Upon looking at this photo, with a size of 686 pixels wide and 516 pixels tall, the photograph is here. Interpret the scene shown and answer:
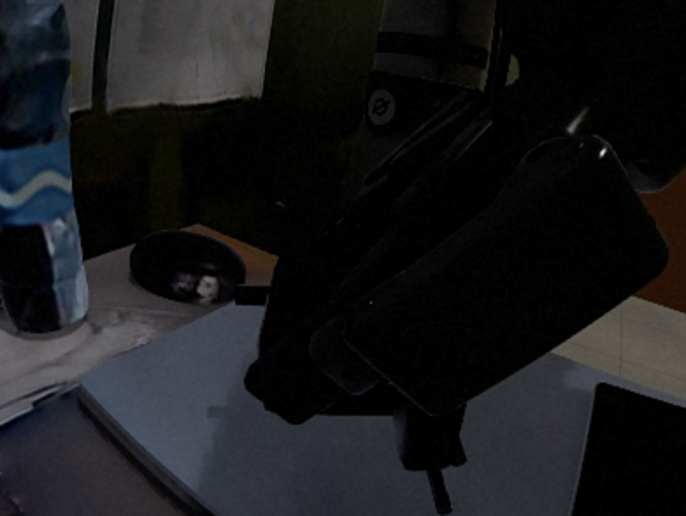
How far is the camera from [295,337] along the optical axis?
119mm

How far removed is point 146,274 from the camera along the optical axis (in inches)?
12.59

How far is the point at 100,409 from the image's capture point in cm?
19.7

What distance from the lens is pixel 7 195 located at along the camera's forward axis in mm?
213

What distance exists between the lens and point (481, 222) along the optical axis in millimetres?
78

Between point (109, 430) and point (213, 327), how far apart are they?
0.095 m

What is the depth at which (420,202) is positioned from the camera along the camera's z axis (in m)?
0.107

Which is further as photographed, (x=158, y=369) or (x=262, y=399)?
(x=158, y=369)

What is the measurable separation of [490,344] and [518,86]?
0.099 meters

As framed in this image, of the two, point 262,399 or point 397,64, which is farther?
point 397,64

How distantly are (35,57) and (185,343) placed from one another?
0.568 feet

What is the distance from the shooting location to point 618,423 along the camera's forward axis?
0.207m

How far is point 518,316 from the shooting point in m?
0.077

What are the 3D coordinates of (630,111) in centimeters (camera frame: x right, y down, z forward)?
(6.5, -3.4, 9.0)

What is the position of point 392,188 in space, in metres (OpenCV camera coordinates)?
(0.017, -0.025, 0.166)

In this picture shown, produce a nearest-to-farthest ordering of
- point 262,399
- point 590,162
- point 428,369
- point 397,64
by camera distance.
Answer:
point 590,162
point 428,369
point 262,399
point 397,64
